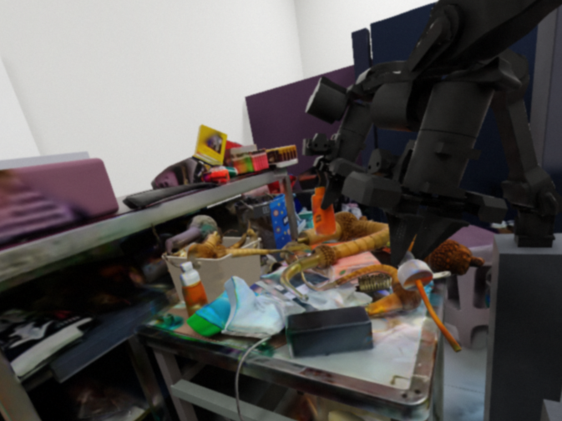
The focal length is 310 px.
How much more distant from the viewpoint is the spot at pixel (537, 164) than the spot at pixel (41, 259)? 6.8 in
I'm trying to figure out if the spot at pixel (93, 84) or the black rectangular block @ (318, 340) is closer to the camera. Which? the black rectangular block @ (318, 340)
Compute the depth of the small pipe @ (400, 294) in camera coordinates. 20.5 in
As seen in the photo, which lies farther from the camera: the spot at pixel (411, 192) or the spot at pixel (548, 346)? the spot at pixel (548, 346)
